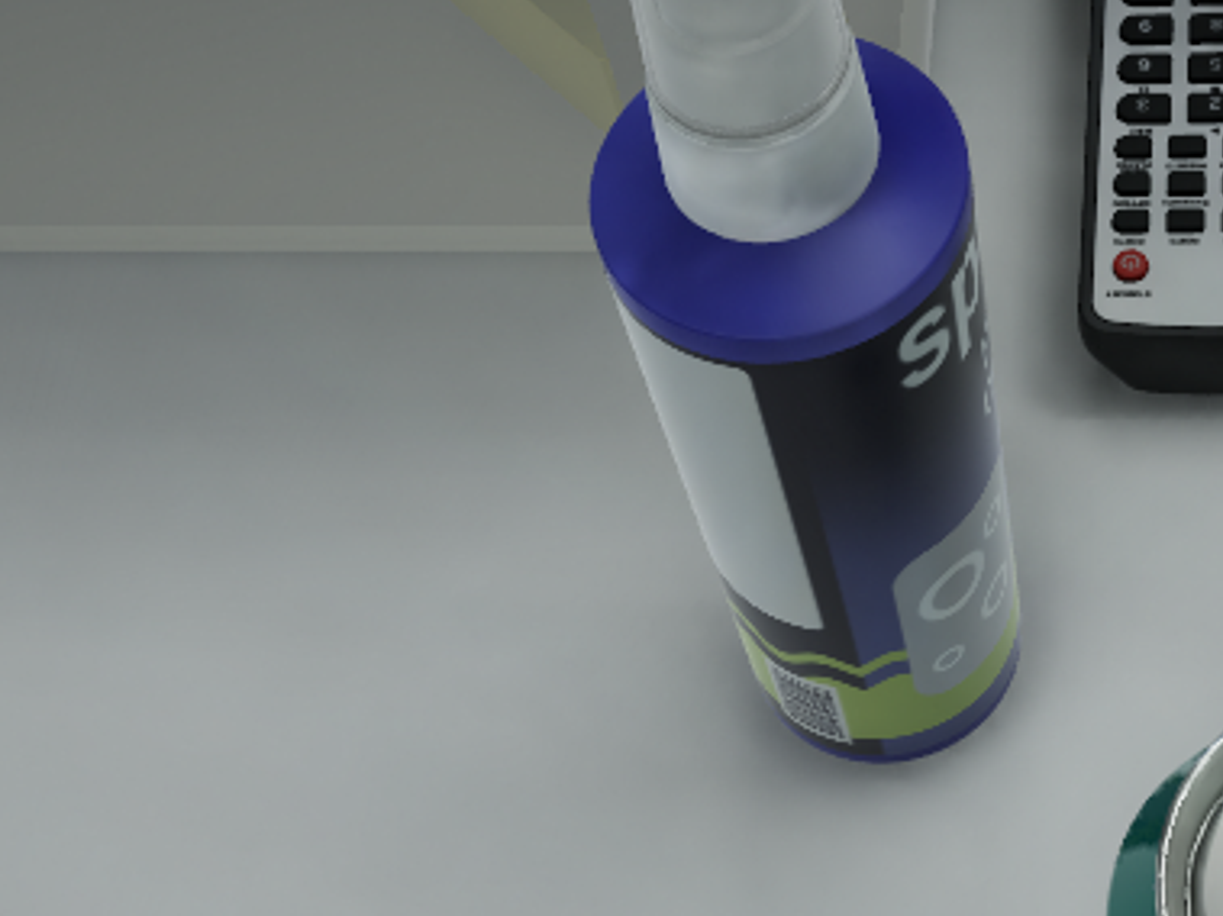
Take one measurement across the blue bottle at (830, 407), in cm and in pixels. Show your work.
Actual span: about 4.8 cm
Endpoints: (671, 448), (993, 366)
Span in the image = sqrt((993 - 671)^2 + (448 - 366)^2) = 332 px
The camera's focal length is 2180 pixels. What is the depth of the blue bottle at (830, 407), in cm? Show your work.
Depth = focal length * actual span / span in the image = 2180 * 4.8 / 332 = 31.5 cm
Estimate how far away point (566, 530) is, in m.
0.427
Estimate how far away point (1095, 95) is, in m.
0.431
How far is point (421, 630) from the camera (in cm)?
42.2
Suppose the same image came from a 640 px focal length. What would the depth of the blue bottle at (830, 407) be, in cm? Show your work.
Depth = focal length * actual span / span in the image = 640 * 4.8 / 332 = 9.3 cm
